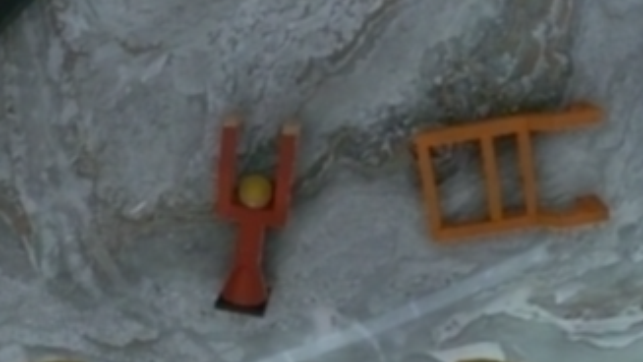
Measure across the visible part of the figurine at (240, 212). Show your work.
True span ≈ 2.6 cm
Edges: (216, 209), (286, 218)
Apparent span = sqrt((286 - 216)^2 + (218 - 209)^2) = 71 px
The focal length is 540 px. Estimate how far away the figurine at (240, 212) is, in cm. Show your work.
Distance = focal length * true span / apparent span = 540 * 2.6 / 71 = 19.8 cm
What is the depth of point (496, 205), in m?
0.19
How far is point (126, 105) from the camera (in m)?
0.20
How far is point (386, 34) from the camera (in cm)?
18.6
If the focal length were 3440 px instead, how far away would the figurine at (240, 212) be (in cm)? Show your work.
Distance = focal length * true span / apparent span = 3440 * 2.6 / 71 = 126.0 cm
